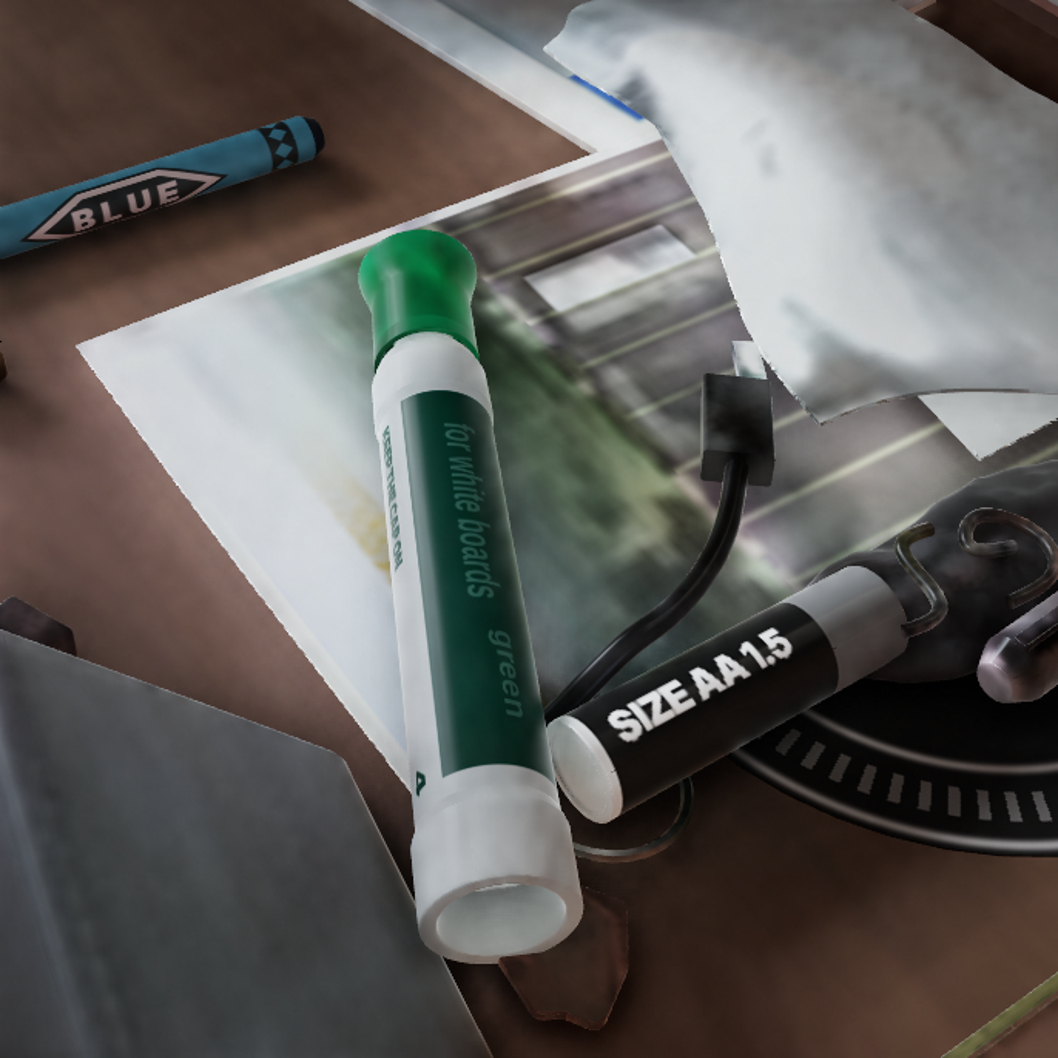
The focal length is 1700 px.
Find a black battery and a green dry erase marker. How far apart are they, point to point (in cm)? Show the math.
Black battery: pixel (728, 670), depth ≈ 20.9 cm
Green dry erase marker: pixel (454, 693), depth ≈ 19.8 cm
Offset in the image plane ≈ 3.3 cm
Depth offset = 20.9 − 19.8 = 1.1 cm
Straight-line distance = √(offset in the image plane² + depth offset²) = √(3.3² + 1.1²) = 3.5 cm
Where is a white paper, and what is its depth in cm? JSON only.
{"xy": [865, 212], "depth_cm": 26.1}
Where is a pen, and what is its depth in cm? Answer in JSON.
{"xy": [1037, 663], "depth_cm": 21.5}
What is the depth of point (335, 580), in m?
0.23
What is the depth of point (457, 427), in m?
0.23
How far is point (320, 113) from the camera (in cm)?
32.0
